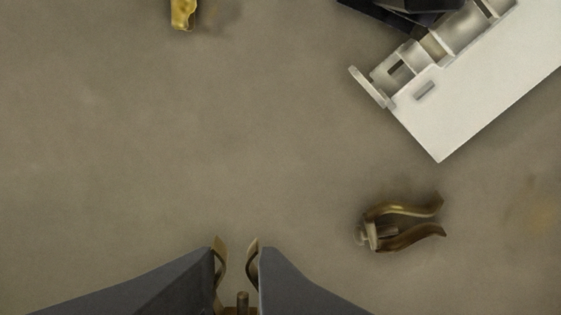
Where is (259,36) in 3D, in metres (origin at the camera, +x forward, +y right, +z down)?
(0.116, -0.005, -0.027)

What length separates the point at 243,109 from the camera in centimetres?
12.1

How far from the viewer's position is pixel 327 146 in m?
0.124

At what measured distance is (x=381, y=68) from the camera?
11.6 centimetres

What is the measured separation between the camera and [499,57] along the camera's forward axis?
97 millimetres

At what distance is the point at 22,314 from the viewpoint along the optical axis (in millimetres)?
142

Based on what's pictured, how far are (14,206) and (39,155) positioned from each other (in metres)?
0.016

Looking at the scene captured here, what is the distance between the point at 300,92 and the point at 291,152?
1.5 centimetres

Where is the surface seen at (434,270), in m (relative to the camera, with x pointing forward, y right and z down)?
(0.136, 0.041, 0.030)

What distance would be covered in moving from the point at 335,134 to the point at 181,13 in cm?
4.5

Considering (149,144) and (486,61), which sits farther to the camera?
(149,144)

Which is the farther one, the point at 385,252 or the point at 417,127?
the point at 385,252

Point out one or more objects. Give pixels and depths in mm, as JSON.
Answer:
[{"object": "brass contact clip", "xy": [372, 210], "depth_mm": 127}]

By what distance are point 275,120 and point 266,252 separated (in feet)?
0.120

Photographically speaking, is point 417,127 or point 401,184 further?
point 401,184

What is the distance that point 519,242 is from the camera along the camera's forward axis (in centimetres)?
13.3

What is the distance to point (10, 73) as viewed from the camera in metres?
0.119

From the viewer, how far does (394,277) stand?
0.448 ft
